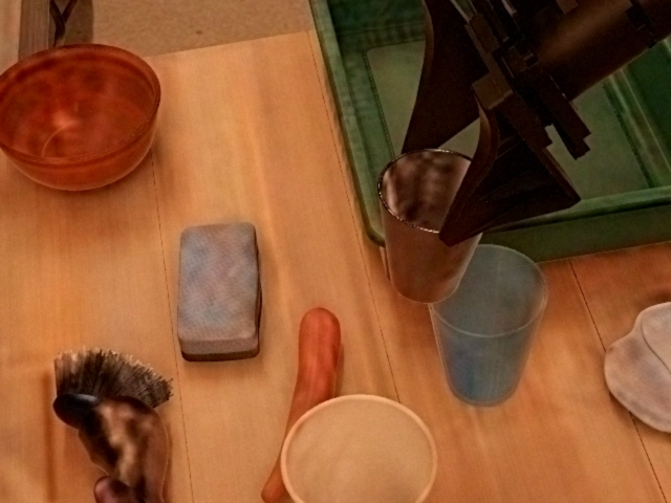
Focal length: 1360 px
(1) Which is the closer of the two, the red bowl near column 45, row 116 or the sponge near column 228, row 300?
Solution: sponge
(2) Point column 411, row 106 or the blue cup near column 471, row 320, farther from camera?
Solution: point column 411, row 106
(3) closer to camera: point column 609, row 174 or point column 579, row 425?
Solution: point column 579, row 425
